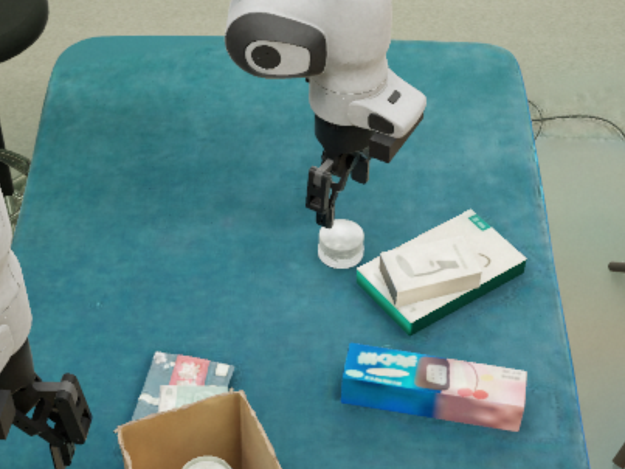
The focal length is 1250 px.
Depth estimate for the white small box located at <456, 274>, please. Give it in feet. A rough figure will do.
Answer: roughly 5 ft
At what distance from the camera does pixel <341, 359> appear in feet? A rough figure will do.
Answer: roughly 5 ft
Depth to pixel <397, 406>, please. Give it in feet. A rough figure will do.
Answer: roughly 5 ft
Pixel <61, 190> or pixel <493, 438>, which one's closer?
Answer: pixel <493, 438>
Which is at a greater distance from the camera, pixel <73, 244> or pixel <163, 404>?
Answer: pixel <73, 244>
How far off is pixel <61, 190> from the white small box located at <456, 274> in feet? A rough figure will do.
Answer: roughly 2 ft
What depth would a depth sensor at the camera report for pixel <145, 311> in feet? A rough figure will do.
Answer: roughly 5 ft
